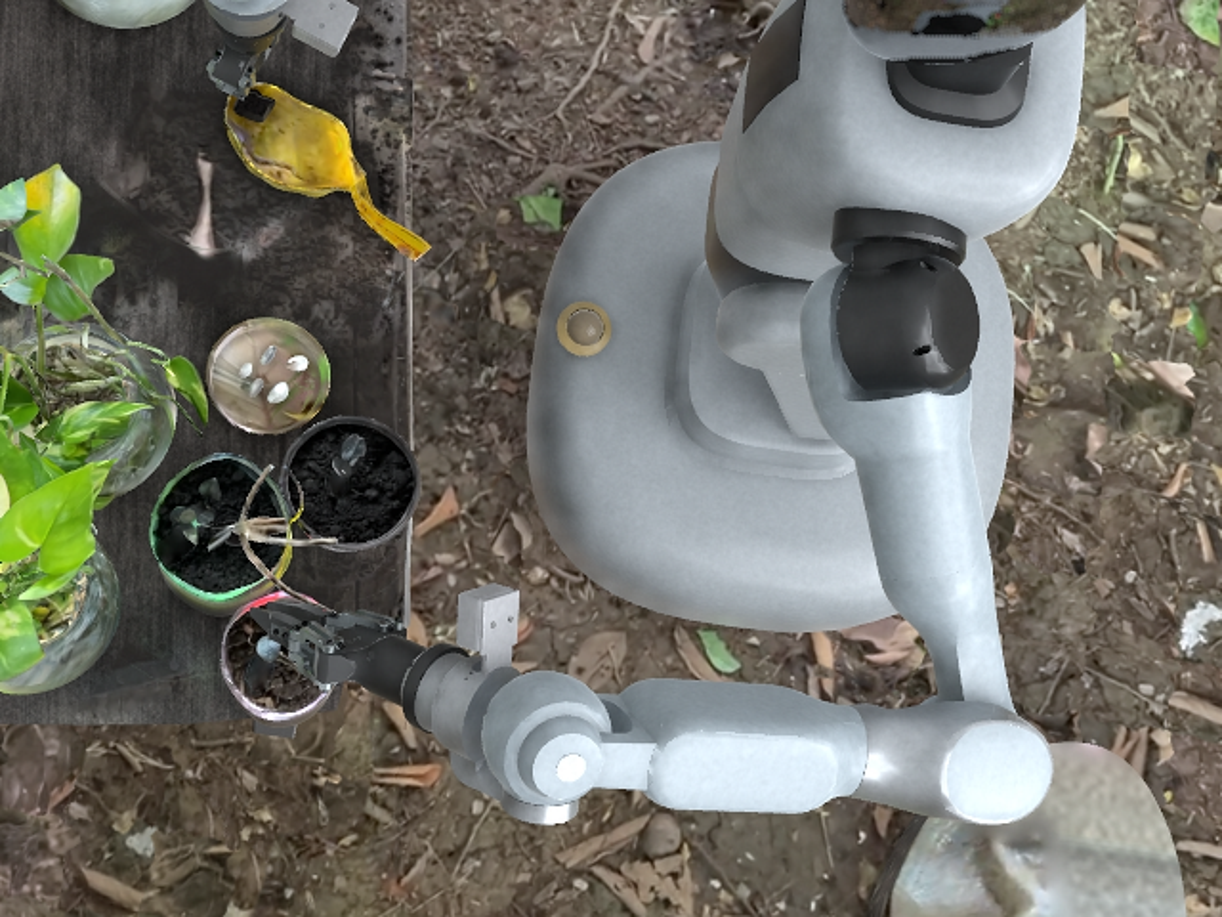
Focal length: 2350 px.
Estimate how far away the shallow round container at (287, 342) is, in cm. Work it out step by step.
True span ~ 11.4 cm
Edges: (206, 376), (330, 376)
Span in pixels = 330 - 206 = 124 px
Depth = focal length * true span / span in pixels = 2350 * 11.4 / 124 = 216.0 cm
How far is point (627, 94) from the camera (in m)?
3.027
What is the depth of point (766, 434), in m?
2.600
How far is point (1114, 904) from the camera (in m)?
2.805
